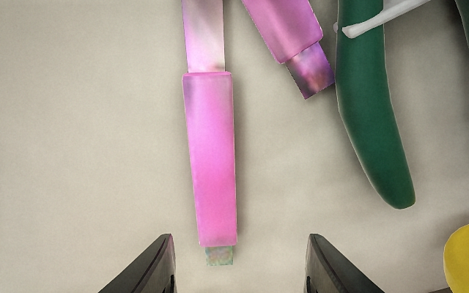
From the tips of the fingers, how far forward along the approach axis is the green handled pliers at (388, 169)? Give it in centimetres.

About 1.0 centimetres.

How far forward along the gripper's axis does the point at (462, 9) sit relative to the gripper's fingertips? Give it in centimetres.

About 1.9 centimetres.

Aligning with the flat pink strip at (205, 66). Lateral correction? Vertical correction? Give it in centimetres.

Left by 1.0 centimetres and up by 5.3 centimetres.

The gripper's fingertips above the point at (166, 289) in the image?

Yes.

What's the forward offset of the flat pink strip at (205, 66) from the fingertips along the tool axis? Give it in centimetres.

About 1.9 centimetres.

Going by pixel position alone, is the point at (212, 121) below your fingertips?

No.

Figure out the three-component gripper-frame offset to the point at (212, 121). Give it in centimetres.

Left by 0.8 centimetres, up by 3.7 centimetres and forward by 1.8 centimetres.

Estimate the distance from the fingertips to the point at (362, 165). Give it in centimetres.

About 4.9 centimetres.

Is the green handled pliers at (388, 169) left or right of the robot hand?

Right.

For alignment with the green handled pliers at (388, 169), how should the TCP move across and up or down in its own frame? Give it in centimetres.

Right by 4.6 centimetres and up by 2.4 centimetres.

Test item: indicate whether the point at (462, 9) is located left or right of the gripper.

Right.

